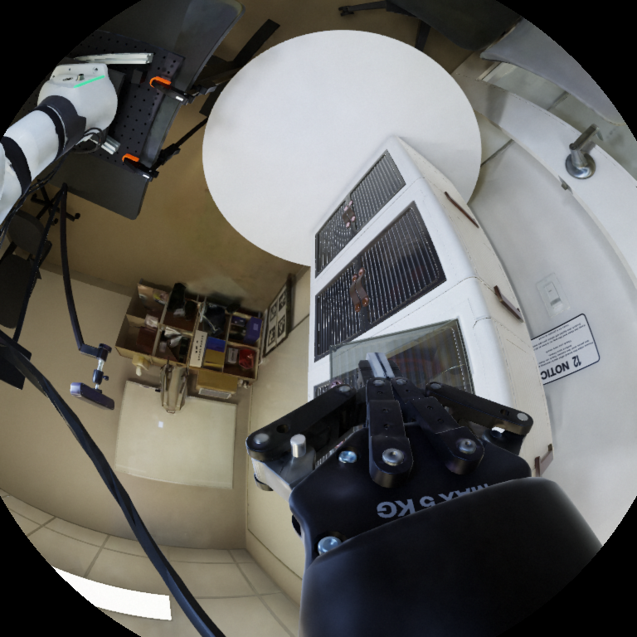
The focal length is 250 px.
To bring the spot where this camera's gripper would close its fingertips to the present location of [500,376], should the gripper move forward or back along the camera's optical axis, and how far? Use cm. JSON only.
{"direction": "forward", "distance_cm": 6.1}

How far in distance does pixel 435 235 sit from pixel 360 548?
421 mm

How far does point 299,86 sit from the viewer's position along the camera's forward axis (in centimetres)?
44.3

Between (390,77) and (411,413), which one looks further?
(390,77)

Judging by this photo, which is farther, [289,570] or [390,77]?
[289,570]

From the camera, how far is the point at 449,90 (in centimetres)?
40.6

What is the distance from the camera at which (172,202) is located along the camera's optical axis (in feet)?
4.828

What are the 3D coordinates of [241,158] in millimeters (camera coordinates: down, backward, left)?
(-482, -628, 232)

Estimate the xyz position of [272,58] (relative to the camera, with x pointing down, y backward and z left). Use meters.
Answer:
(-0.631, -0.366, 0.112)

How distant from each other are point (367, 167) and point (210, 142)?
1.549ft

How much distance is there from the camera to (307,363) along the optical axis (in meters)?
1.593

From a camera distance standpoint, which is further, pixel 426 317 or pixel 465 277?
pixel 426 317

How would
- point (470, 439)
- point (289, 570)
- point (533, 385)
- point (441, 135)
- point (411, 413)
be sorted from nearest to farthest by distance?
point (470, 439)
point (411, 413)
point (533, 385)
point (441, 135)
point (289, 570)

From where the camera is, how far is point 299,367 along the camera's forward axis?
1686 mm

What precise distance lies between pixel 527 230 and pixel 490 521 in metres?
0.860

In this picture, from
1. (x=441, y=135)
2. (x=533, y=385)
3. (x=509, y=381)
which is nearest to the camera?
(x=509, y=381)

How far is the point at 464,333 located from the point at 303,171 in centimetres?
65.8

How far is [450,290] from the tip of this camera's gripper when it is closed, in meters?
0.226

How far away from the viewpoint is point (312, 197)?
77.1 cm

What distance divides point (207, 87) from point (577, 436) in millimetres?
1114

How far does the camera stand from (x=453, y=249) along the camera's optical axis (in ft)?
1.078

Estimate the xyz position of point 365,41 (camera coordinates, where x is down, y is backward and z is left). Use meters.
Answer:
(-0.656, -0.322, -0.111)

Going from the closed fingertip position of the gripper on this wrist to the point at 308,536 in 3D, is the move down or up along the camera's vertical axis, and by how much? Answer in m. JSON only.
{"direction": "down", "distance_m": 0.022}

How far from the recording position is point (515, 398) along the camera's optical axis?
0.710 feet

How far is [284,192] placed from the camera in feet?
2.452

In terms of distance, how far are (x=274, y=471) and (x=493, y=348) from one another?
0.280 metres

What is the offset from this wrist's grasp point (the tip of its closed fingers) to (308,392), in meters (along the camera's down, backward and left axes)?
(0.151, -0.438, 0.060)
